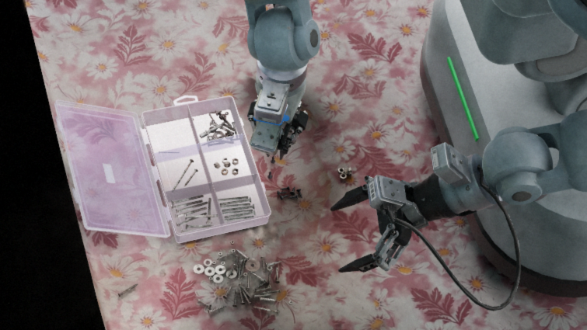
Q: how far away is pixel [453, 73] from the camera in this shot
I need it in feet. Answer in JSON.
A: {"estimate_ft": 7.8}
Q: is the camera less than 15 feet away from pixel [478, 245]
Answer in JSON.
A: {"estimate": true}
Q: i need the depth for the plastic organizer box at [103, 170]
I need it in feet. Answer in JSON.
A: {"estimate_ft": 7.9}
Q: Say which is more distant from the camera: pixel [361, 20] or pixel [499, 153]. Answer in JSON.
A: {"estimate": "pixel [361, 20]"}
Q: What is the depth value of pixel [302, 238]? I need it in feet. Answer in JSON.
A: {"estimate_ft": 8.1}
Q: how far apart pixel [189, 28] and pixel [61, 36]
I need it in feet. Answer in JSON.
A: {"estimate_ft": 0.7}
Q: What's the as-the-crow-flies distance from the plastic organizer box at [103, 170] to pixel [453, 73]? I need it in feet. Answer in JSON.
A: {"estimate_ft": 1.9}
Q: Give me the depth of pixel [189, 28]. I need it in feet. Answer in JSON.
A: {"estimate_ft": 8.8}
